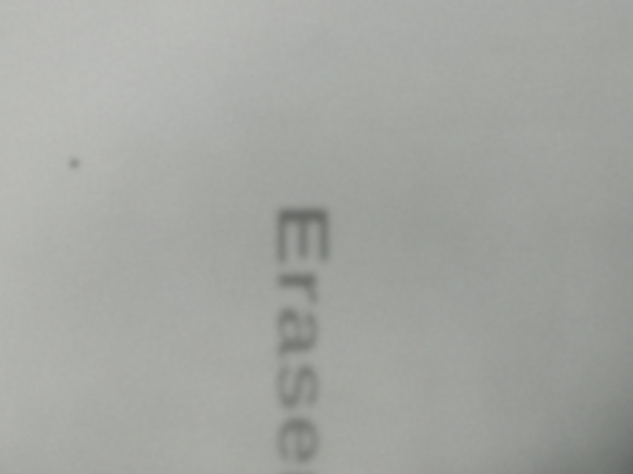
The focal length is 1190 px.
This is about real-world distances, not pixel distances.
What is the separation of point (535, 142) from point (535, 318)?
14mm

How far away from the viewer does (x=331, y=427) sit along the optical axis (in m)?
0.091

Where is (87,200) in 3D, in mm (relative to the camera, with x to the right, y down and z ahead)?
(-18, -3, 94)

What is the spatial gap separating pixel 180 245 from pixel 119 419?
0.014m

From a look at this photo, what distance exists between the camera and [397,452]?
9.1 centimetres

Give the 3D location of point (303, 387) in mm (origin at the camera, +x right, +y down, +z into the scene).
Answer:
(-1, 12, 91)

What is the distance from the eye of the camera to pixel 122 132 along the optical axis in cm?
9.4

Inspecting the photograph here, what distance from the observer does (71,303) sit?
93mm

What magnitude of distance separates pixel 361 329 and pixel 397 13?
2.5 centimetres

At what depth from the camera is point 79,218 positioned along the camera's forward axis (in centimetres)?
9.4

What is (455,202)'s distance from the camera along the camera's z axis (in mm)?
93

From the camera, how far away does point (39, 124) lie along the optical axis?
0.095 meters

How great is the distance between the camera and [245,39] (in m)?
0.095

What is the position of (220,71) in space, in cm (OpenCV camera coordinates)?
(-0.7, -1.3, 9.4)

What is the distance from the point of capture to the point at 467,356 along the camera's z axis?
92mm
